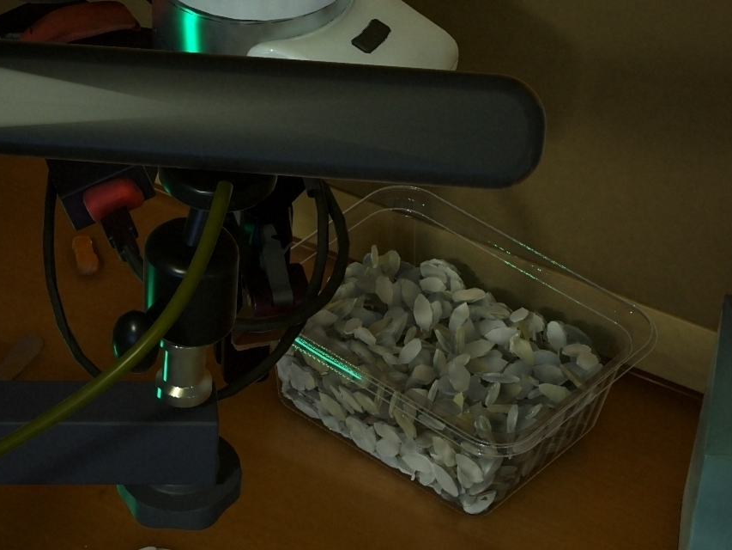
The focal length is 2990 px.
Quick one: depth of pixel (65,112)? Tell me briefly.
I'd estimate 0.8 m.

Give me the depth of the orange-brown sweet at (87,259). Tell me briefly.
That's 1.6 m.

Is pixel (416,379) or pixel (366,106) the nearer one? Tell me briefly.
That's pixel (366,106).

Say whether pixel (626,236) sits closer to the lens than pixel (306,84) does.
Nope.

